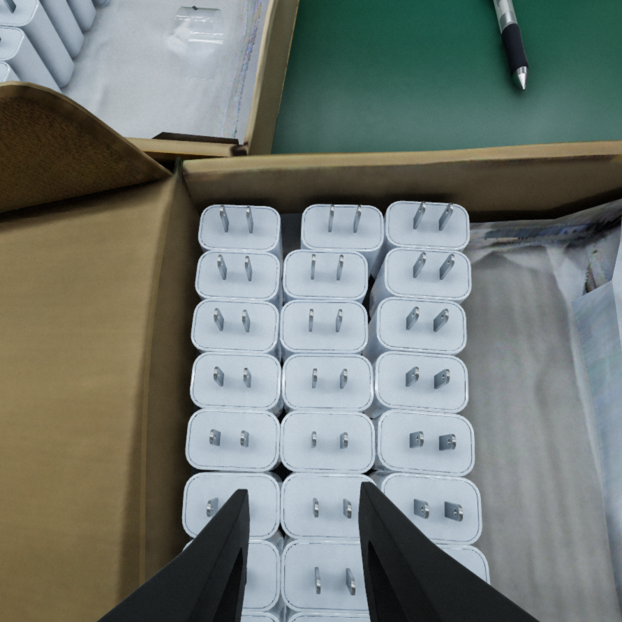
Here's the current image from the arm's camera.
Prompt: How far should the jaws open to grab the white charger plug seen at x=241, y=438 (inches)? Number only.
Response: 1.0

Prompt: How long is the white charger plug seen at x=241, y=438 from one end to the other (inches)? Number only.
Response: 1.6

